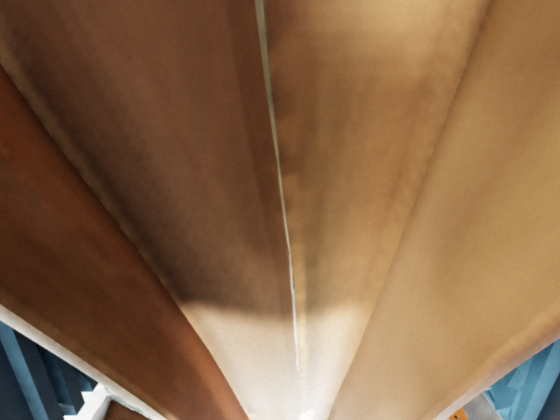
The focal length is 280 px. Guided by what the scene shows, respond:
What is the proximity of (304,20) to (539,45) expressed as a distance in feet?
0.065

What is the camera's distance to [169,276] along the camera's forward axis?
6.0 centimetres

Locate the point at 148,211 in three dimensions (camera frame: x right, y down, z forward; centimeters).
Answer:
(-2.2, 0.0, 4.7)

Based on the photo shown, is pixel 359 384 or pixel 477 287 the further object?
pixel 359 384

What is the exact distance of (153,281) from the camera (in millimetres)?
57

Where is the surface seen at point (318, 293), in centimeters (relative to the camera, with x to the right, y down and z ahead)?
(0.8, 1.8, 6.1)

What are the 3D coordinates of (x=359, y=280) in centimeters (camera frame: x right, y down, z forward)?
(1.8, 1.5, 6.3)

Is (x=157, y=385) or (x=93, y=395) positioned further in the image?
(x=93, y=395)

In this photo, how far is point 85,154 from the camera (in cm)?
4.0

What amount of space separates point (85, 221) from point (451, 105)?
0.050 m

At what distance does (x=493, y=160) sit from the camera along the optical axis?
2.9cm

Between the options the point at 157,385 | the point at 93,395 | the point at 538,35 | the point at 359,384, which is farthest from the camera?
the point at 93,395

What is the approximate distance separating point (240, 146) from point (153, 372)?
0.132 ft

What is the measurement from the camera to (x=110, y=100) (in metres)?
0.033

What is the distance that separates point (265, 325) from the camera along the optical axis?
2.66 inches

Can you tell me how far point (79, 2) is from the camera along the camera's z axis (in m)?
0.027

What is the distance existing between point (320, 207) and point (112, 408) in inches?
47.63

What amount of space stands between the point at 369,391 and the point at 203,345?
46 mm

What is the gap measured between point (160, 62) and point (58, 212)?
0.021 meters

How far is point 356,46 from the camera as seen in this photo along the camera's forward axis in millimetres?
29

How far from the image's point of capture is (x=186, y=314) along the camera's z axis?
0.070m

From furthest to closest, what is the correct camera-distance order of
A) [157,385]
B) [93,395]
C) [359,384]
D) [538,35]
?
1. [93,395]
2. [359,384]
3. [157,385]
4. [538,35]

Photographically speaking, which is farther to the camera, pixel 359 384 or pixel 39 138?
pixel 359 384
